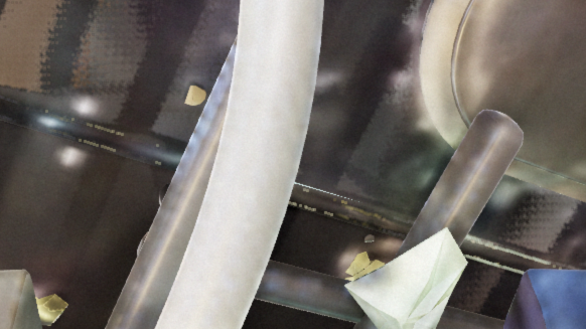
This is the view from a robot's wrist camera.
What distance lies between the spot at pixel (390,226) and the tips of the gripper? It measures 15.2 cm.
